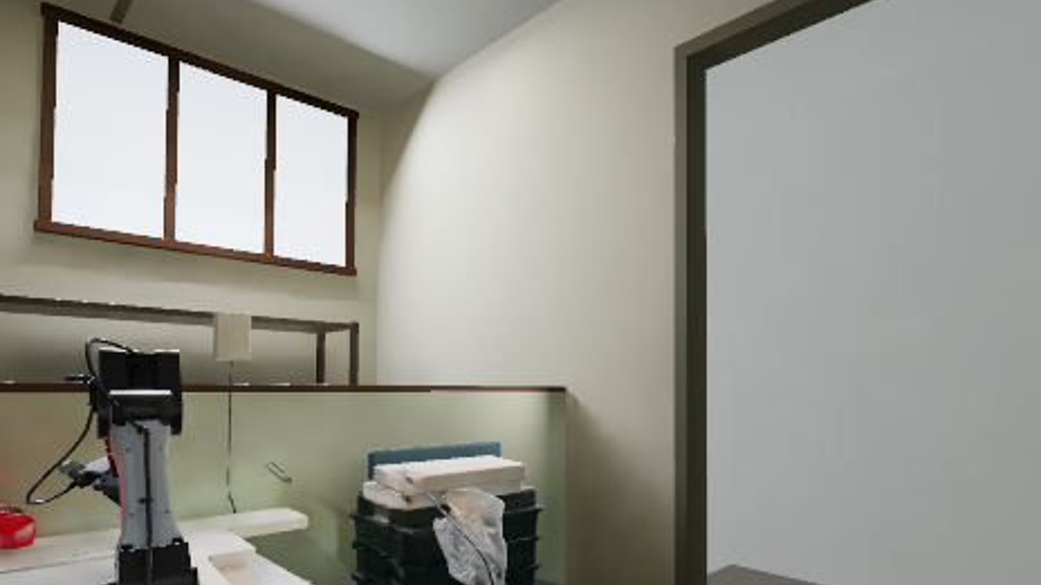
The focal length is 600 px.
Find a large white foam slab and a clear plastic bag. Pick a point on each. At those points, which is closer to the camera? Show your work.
Large white foam slab: pixel (212, 543), depth ≈ 113.3 cm
Clear plastic bag: pixel (463, 568), depth ≈ 136.0 cm
Comparison: 113.3 < 136.0
Answer: large white foam slab
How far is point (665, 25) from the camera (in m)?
1.974
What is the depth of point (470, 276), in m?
2.691
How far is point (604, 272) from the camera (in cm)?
213.2
